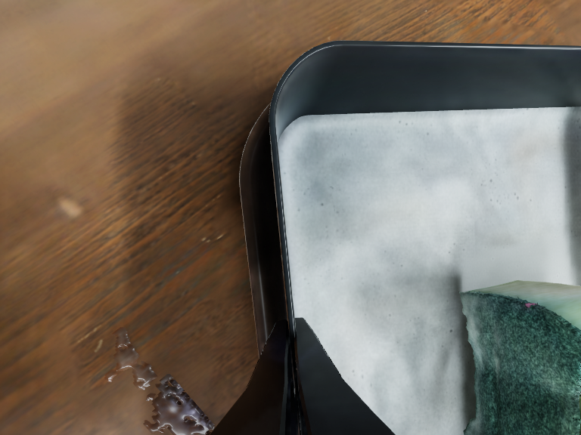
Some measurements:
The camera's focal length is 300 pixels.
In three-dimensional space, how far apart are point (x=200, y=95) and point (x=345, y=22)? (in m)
I get 0.076 metres.
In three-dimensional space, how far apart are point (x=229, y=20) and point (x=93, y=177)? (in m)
I get 0.088 metres.
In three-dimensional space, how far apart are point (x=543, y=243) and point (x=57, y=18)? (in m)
I get 0.233 metres.
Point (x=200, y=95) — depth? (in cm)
12.8 centimetres.
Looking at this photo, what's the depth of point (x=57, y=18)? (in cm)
Point (x=57, y=18) sits about 11.8 centimetres away.
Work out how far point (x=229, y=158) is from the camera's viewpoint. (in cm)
Maybe 13.0 centimetres.
